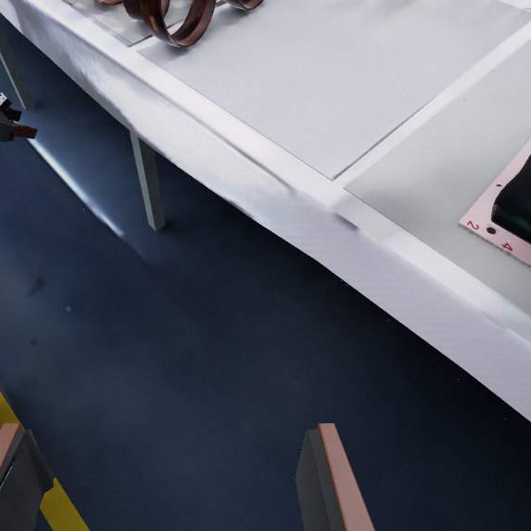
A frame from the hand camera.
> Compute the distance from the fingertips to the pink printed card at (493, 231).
About 17.7 in straight-line.
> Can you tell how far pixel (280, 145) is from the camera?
Somewhere near 19.5 in.
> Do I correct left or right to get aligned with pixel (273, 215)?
Right for pixel (273, 215).
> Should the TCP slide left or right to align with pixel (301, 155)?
That's right.
